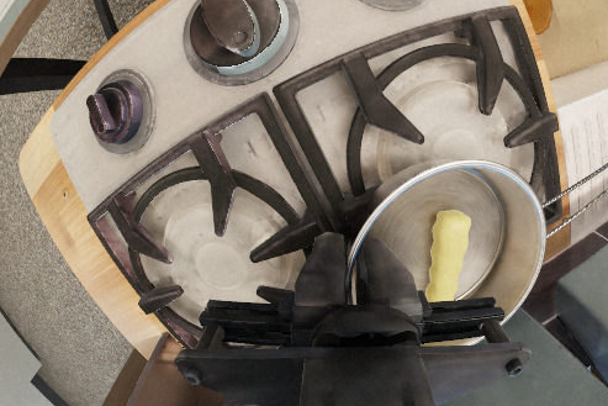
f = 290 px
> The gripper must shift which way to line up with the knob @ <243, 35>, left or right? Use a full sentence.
Relative to the end effector, the knob @ <243, 35> falls on the left.
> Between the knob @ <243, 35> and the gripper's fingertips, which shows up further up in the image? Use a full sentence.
The knob @ <243, 35> is further up in the image.
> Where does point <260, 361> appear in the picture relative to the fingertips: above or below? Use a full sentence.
Point <260, 361> appears below the fingertips in the picture.
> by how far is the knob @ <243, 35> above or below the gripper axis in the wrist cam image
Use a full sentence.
In the wrist camera image, the vertical offset of the knob @ <243, 35> from the gripper's pointing line is 9.6 cm up.
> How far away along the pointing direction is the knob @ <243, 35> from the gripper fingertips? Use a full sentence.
Only counting the approach direction, the knob @ <243, 35> is forward of the fingertip plane by 0.6 cm.
